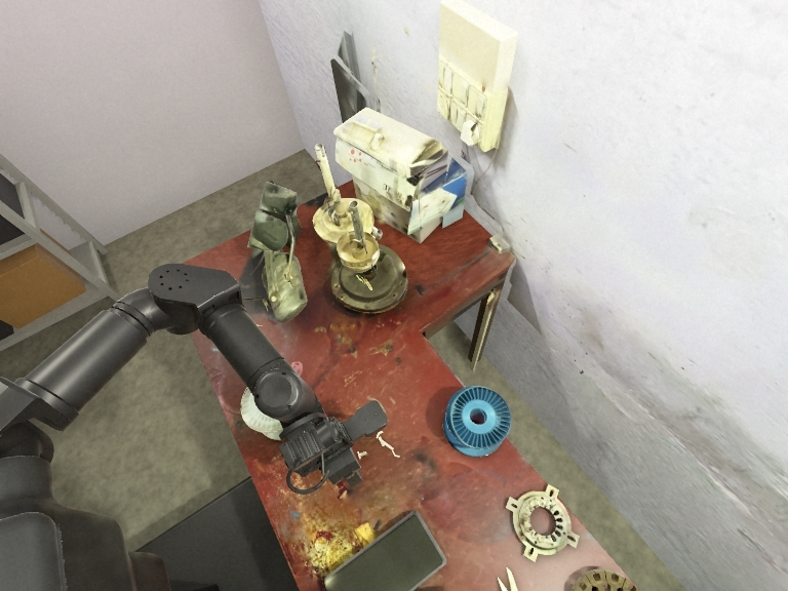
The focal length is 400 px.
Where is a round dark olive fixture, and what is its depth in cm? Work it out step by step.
Position in the image: (376, 277)
Endpoints: (331, 285), (384, 245)
Span in the image = √((384 - 331)² + (285 - 245)²) = 66 px
True span ≈ 18.6 cm
Distance from the camera = focal length · true span / span in the image = 400 · 18.6 / 66 = 112.7 cm
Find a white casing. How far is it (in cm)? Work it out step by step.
Position in the image: (375, 145)
Endpoints: (364, 183), (400, 123)
Span in the image = √((400 - 364)² + (183 - 123)²) = 70 px
True span ≈ 17.7 cm
Distance from the camera = focal length · true span / span in the image = 400 · 17.7 / 70 = 101.1 cm
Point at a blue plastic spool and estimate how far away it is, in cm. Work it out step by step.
Position in the image: (483, 436)
Endpoints: (465, 455), (488, 388)
Span in the image = √((488 - 465)² + (455 - 388)²) = 71 px
True span ≈ 15.8 cm
Distance from the camera = focal length · true span / span in the image = 400 · 15.8 / 71 = 89.0 cm
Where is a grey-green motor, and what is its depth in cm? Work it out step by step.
Position in the image: (289, 285)
Endpoints: (261, 273), (300, 266)
Span in the image = √((300 - 261)² + (273 - 266)²) = 40 px
True span ≈ 10.2 cm
Distance from the camera = focal length · true span / span in the image = 400 · 10.2 / 40 = 102.0 cm
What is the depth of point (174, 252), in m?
2.207
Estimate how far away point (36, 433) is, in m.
0.557
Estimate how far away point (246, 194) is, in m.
2.398
